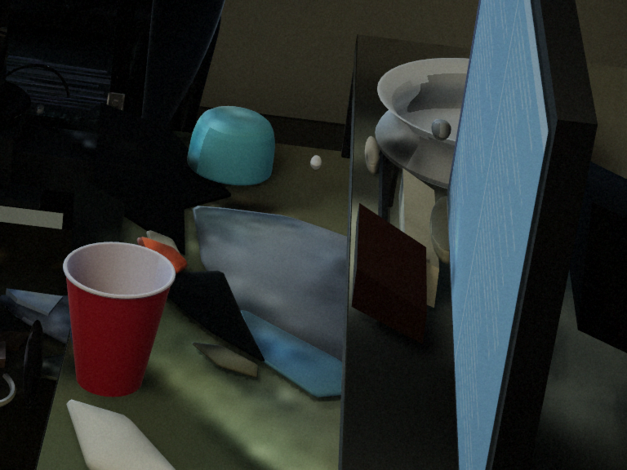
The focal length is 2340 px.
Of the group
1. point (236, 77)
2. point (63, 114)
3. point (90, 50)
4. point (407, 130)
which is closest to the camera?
point (407, 130)

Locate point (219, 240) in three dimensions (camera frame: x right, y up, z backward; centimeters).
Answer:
(-9.7, -0.5, -239.6)

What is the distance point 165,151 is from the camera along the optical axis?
2574mm

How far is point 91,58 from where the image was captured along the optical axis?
2.947 meters

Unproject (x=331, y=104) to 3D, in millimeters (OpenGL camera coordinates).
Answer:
(33, 248, -4421)

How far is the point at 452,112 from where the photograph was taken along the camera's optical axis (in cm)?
238.1

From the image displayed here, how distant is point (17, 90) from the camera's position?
257.2cm

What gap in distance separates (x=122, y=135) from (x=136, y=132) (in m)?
0.019

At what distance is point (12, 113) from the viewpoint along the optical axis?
252.0 cm

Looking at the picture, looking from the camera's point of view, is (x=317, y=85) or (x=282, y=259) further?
(x=317, y=85)

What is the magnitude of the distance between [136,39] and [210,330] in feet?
2.727

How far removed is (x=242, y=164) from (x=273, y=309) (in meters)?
0.278

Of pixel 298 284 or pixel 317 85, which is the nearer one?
pixel 298 284

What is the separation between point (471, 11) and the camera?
14.192 feet

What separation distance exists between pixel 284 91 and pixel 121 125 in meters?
1.806

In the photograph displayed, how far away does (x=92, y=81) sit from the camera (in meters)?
2.884

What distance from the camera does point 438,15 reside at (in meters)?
4.332
